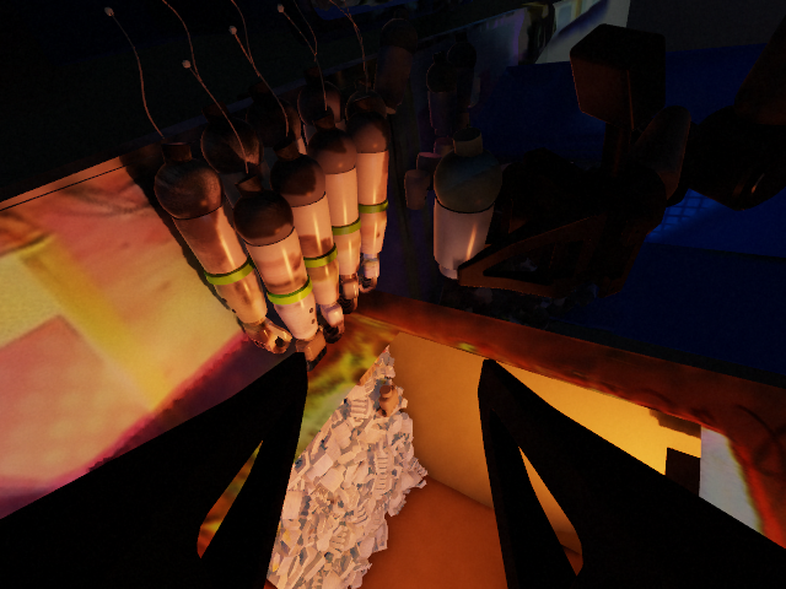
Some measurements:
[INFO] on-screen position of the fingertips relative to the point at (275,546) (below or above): above
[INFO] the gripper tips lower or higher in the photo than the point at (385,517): higher
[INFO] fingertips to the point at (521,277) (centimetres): 15
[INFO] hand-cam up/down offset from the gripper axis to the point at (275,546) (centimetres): down by 30
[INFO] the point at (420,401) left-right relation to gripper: right
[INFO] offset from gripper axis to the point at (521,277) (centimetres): right by 8; down by 3
